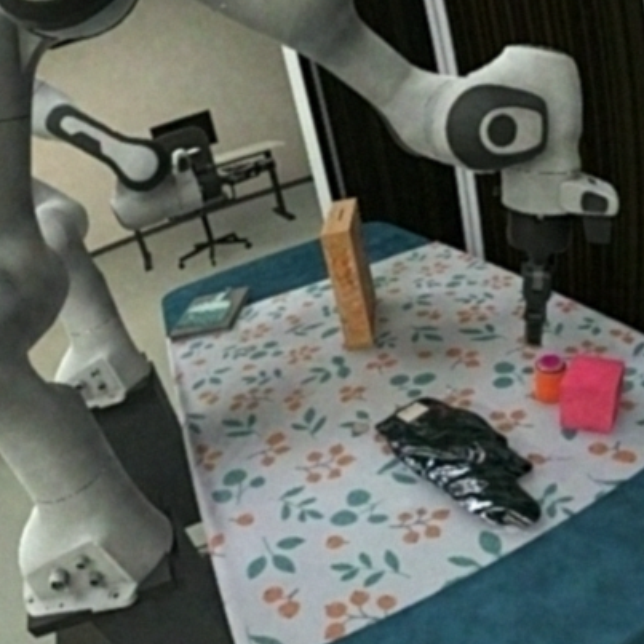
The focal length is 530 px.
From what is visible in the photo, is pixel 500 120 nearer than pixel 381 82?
Yes

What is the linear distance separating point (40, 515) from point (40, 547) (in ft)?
0.13

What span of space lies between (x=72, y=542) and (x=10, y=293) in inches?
10.80

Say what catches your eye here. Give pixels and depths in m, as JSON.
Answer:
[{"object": "pink cube", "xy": [592, 398], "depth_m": 0.577}]

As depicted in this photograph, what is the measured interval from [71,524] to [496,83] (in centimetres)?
61.8

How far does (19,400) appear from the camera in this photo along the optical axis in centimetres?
42.3

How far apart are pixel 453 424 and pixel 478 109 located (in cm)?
39.0

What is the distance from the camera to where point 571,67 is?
45.0 cm

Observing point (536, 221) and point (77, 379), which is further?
point (77, 379)

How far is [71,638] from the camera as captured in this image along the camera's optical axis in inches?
43.05

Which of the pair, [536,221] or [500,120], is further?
[536,221]

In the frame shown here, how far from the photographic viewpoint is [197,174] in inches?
40.90

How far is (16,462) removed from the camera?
1.502 feet

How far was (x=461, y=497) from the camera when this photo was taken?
21.30 inches

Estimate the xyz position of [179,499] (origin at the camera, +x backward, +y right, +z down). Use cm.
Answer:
(-109.4, -31.9, 38.7)

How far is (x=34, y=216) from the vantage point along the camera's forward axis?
1.416ft

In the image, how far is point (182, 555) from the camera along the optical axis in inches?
23.73

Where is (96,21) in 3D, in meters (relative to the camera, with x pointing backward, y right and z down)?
(-0.335, -0.171, -0.232)
